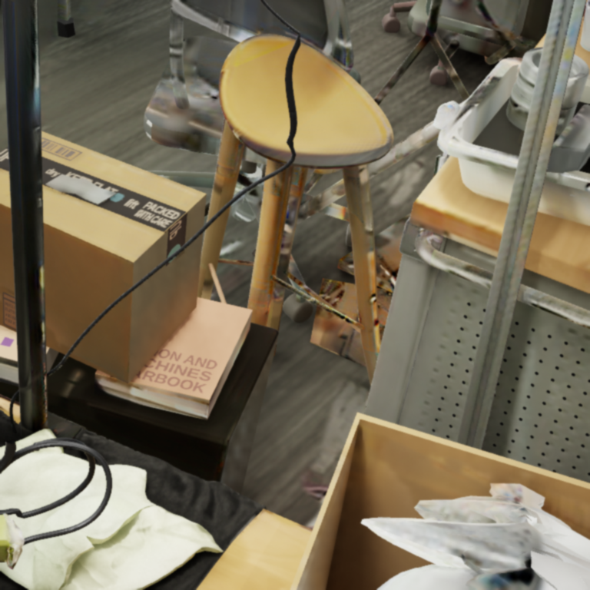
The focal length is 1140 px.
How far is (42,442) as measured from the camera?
0.961 metres

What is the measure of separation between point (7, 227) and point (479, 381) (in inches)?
30.34

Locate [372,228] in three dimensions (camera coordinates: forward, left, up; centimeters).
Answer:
(223.2, -15.3, 13.0)

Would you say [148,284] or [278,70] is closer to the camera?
[148,284]

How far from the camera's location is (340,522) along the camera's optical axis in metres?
1.064

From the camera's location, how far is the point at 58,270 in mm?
1784

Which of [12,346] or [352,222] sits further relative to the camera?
[352,222]

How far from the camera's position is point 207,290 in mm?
2610

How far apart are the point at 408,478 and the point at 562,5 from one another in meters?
0.655

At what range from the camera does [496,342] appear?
5.236 feet

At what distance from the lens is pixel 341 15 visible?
2.269 m

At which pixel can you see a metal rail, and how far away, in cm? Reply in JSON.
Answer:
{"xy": [525, 180], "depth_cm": 147.3}

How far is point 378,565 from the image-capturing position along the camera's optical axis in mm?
1084

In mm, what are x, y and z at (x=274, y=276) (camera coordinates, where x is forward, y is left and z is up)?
(2163, 39, 34)

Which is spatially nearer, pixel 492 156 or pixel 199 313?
pixel 492 156

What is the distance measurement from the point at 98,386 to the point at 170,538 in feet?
2.353

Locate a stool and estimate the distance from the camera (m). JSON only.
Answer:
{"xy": [335, 129], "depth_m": 2.118}

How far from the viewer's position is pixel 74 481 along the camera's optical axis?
1.235 metres

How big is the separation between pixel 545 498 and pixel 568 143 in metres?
0.715
